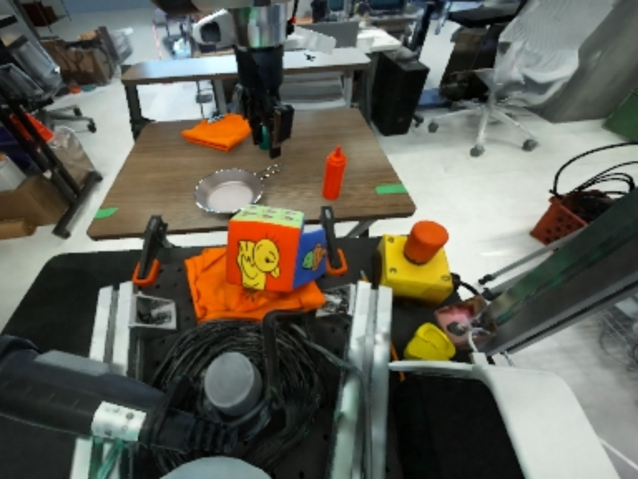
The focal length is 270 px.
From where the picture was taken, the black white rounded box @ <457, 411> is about 8.9 inches away.
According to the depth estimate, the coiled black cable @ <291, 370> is 9.7 inches from the camera.
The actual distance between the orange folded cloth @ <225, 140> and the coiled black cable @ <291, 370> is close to 22.3 inches.
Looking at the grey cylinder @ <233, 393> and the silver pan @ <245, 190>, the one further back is the silver pan.
